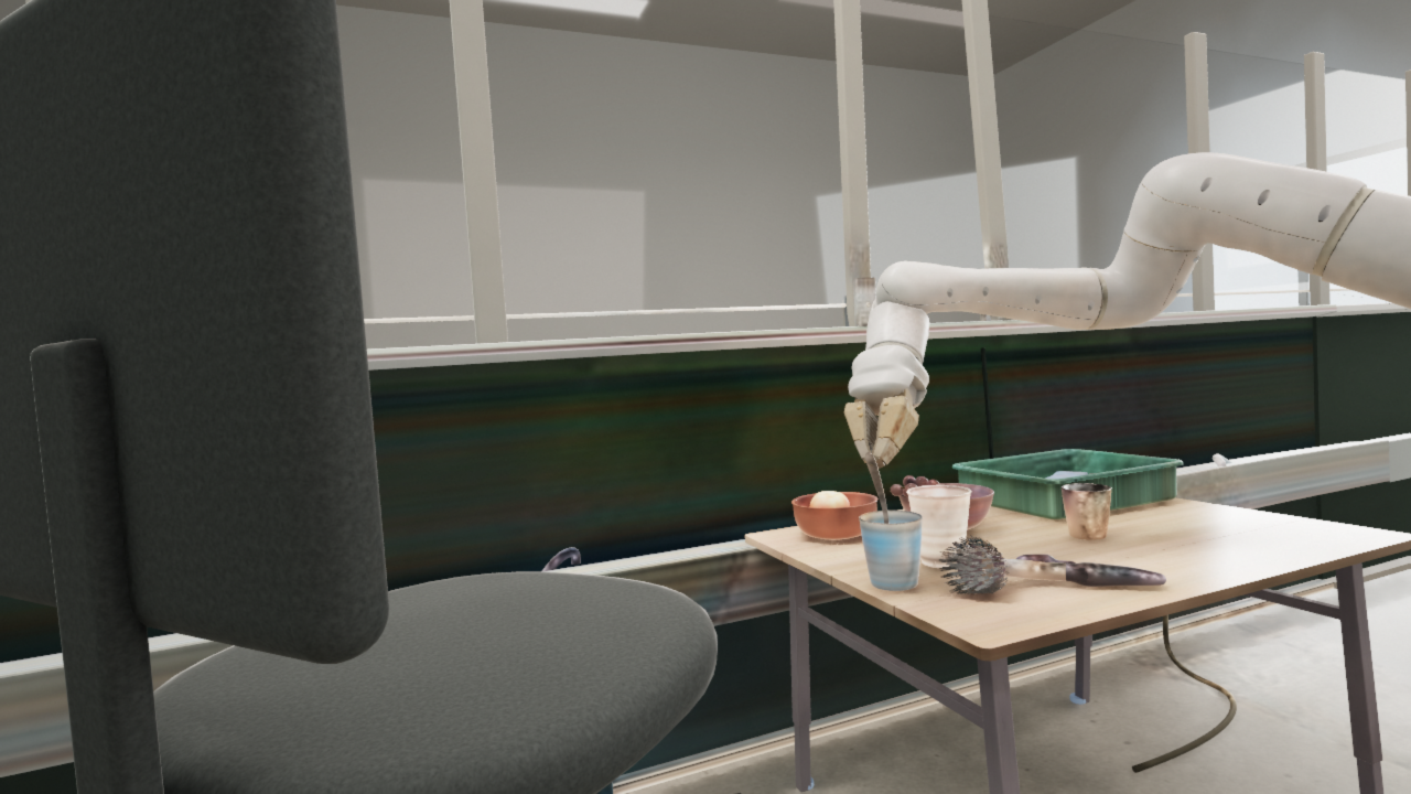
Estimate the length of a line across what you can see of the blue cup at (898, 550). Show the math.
Actual size: about 7.1 cm
Endpoints: (864, 550), (920, 550)
Size in pixels = 920 - 864 = 56 px
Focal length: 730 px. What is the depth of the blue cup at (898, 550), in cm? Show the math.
Depth = focal length * actual size / size in pixels = 730 * 7.1 / 56 = 92.6 cm
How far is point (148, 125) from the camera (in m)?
0.384
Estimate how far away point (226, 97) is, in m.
0.350
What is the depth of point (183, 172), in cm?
37.2
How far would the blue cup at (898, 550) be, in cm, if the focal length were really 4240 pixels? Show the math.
Depth = focal length * actual size / size in pixels = 4240 * 7.1 / 56 = 537.6 cm
